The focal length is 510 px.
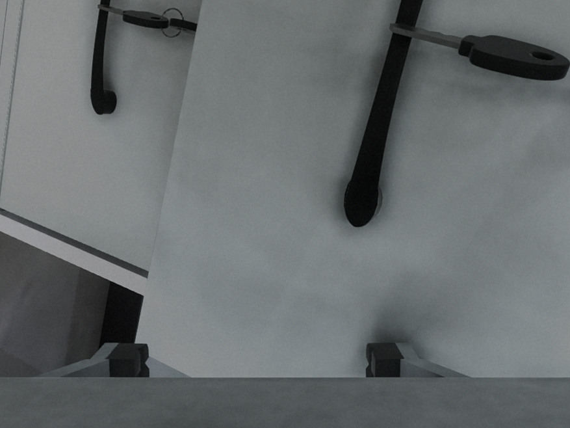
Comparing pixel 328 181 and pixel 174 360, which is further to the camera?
pixel 174 360

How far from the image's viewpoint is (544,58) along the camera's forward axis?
0.442 feet

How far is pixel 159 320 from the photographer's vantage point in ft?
0.738

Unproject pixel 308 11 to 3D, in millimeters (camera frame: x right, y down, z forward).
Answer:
(8, -73, 182)

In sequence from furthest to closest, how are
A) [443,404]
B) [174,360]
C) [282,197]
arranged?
[174,360]
[282,197]
[443,404]

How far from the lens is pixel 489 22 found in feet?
0.526

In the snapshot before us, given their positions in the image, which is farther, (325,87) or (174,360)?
(174,360)

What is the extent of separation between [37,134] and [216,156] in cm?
20.5

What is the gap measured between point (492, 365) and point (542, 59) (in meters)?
0.100

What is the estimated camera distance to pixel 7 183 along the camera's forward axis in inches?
14.35

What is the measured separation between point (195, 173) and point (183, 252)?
3.4 centimetres

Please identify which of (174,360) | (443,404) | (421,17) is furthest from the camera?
(174,360)

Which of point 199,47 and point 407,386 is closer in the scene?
point 407,386

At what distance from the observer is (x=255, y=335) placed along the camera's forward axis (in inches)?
8.15

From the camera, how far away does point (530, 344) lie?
167mm

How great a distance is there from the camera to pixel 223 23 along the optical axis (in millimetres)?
196

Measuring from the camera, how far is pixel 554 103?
0.156m

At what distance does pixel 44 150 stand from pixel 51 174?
17 millimetres

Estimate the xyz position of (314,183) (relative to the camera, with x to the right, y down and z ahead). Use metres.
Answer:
(0.011, -0.011, 0.189)

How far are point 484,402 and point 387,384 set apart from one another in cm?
2.2

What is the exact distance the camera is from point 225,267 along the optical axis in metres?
0.209

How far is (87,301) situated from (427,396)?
2.988 feet

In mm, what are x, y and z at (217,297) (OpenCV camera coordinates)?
(-28, 35, 212)
